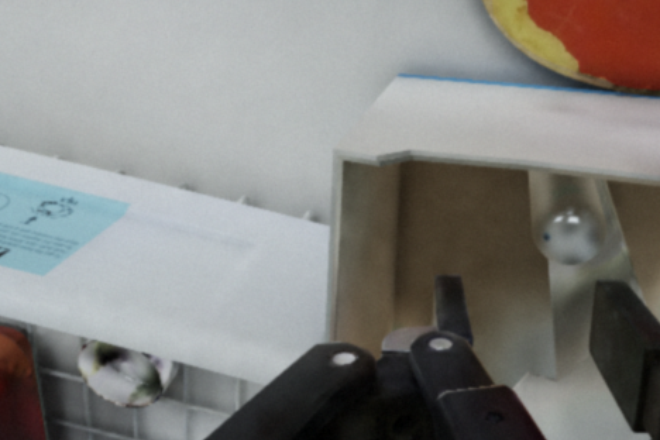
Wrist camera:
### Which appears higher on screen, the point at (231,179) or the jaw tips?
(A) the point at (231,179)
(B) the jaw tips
A

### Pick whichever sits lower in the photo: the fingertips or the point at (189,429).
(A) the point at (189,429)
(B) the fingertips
A

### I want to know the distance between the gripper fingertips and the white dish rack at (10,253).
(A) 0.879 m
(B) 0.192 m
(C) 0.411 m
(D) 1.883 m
B

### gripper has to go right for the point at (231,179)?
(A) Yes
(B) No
B

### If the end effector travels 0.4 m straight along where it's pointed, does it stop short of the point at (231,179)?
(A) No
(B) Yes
A

